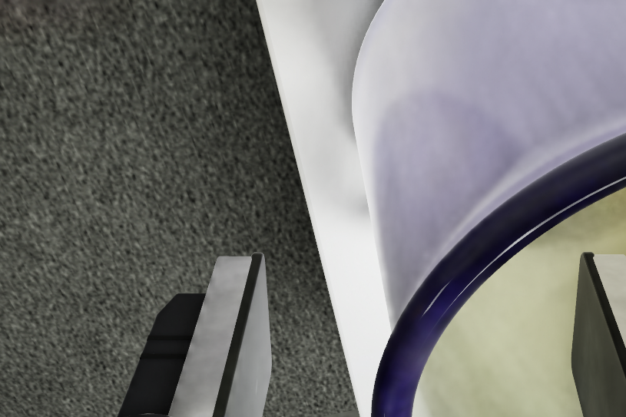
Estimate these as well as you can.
lateral move to align with pixel [332, 257] (m) ... 0.018 left
required lateral move for pixel [541, 36] ... right
pixel [448, 21] fingertip range (m) ... 0.044
wrist cam up-down from the gripper axis to pixel [541, 36] (m) ... 0.038 up
